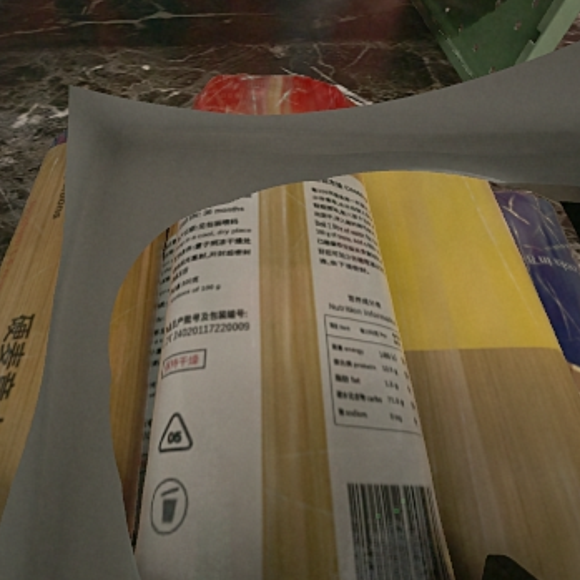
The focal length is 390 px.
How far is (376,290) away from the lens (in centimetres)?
12.5

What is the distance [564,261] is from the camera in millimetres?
175

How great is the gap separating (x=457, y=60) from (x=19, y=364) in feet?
1.104

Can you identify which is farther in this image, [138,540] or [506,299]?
[506,299]

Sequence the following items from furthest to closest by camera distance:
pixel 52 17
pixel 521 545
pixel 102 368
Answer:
1. pixel 52 17
2. pixel 521 545
3. pixel 102 368

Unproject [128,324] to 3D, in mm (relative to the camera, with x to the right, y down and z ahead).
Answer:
(-59, 12, 137)

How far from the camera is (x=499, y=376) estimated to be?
13.1cm

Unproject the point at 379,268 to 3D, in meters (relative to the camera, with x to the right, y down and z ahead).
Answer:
(0.029, -0.008, 0.132)

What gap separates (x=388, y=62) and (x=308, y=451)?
0.307m

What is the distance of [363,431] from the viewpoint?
9.9 cm

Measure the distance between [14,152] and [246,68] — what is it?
17.3cm

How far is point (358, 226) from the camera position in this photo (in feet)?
0.448

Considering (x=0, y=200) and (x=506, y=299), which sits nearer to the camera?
(x=506, y=299)

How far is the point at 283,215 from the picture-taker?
127mm

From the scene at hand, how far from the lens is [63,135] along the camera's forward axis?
0.197 metres

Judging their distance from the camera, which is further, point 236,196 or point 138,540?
point 138,540

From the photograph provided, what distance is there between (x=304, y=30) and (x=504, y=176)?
36.5 cm

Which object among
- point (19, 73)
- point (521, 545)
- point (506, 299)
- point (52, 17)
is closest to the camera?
point (521, 545)

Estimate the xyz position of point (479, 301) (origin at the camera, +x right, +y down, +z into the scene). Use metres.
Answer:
(0.065, 0.003, 0.144)

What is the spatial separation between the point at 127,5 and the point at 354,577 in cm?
41.9

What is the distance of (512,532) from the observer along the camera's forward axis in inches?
4.44

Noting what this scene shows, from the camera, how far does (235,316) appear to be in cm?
10.7
